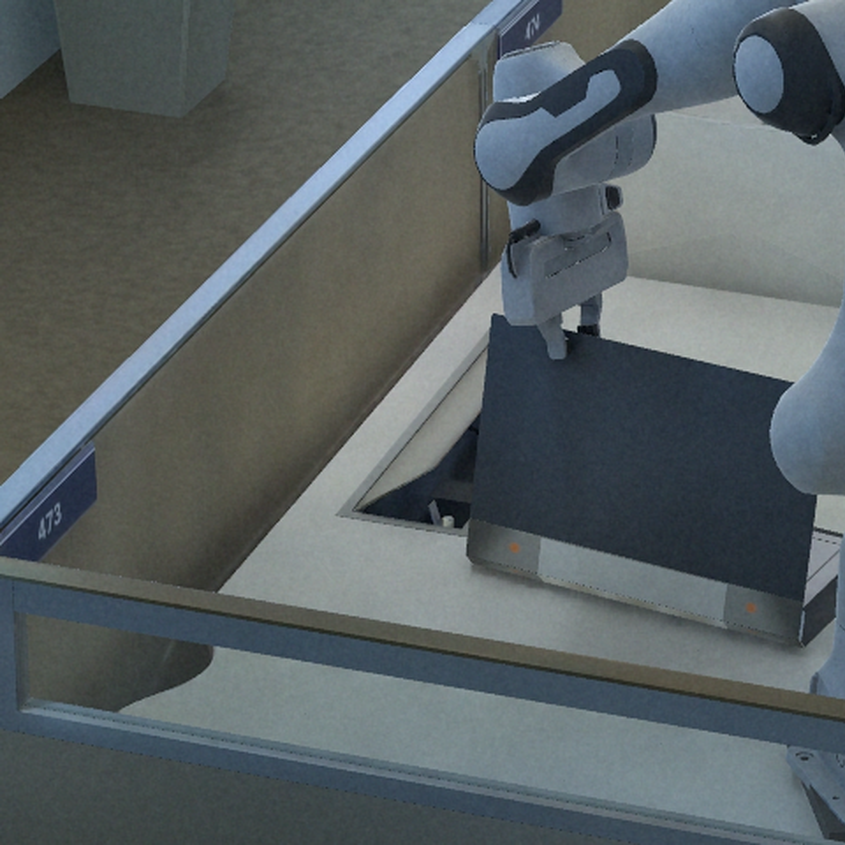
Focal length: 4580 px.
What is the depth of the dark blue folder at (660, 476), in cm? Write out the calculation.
True span ≈ 25.4 cm
Edges: (631, 603), (688, 357)
Span in pixels = √((688 − 631)² + (603 − 357)²) = 253 px
Depth = focal length × true span / span in pixels = 4580 × 25.4 / 253 = 459.8 cm
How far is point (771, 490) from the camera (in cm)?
434.2
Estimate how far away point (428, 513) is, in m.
4.744
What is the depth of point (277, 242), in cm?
457.5
